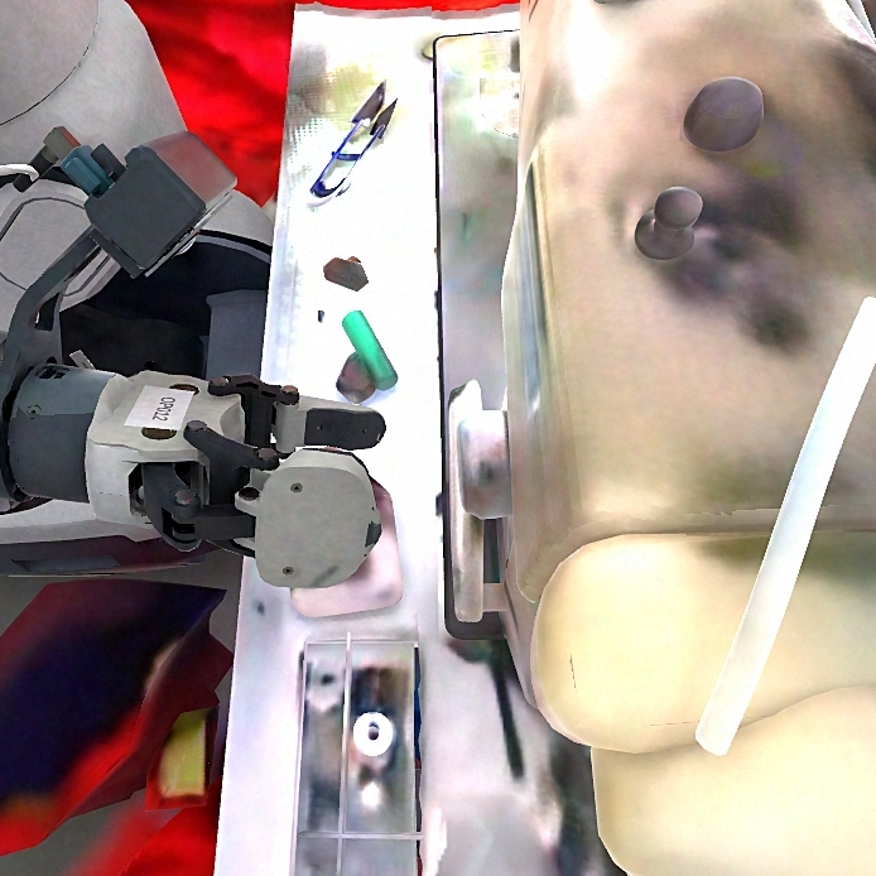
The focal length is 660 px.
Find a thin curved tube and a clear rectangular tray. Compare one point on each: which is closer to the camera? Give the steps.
Thin curved tube: pixel (832, 437), depth: about 12.5 cm
Clear rectangular tray: pixel (350, 678), depth: about 35.9 cm
Comparison: 12.5 < 35.9
Closer to the camera: thin curved tube
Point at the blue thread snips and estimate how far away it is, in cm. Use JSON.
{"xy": [361, 115], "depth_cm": 50.1}
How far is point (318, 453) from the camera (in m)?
0.242
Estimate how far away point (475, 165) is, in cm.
48.0
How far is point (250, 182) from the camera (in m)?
1.450
